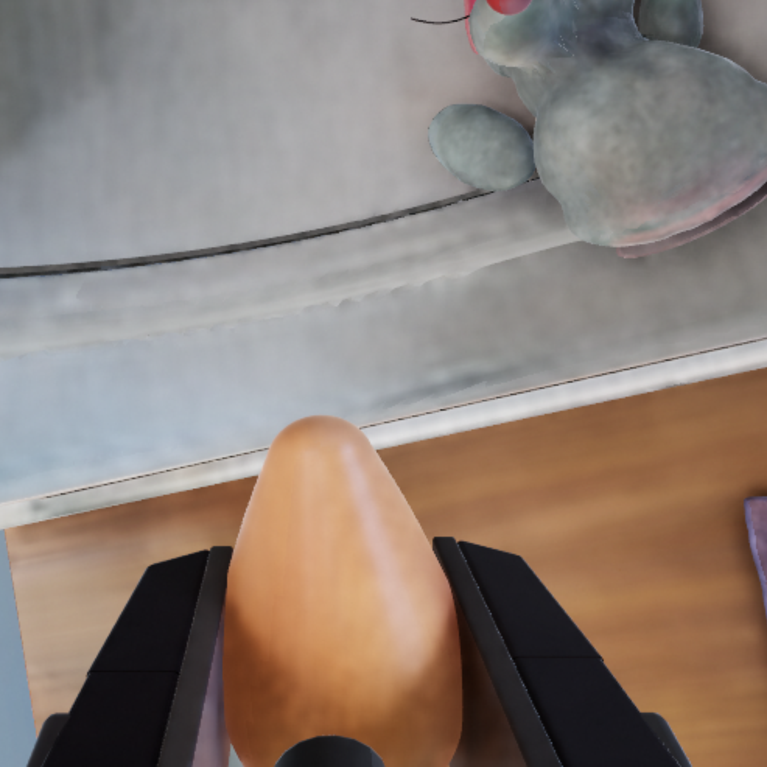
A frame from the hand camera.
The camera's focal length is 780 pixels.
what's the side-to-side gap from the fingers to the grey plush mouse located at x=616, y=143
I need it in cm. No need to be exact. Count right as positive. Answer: 5
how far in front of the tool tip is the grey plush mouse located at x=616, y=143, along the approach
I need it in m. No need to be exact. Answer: 0.03
